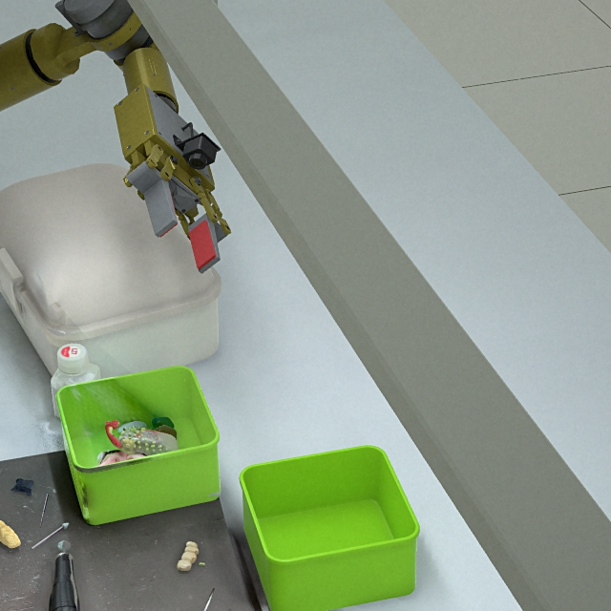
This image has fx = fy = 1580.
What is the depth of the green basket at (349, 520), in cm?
140.2
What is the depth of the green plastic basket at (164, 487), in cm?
146.6
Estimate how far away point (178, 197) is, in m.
1.509
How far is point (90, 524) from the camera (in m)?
1.460
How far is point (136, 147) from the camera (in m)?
1.505
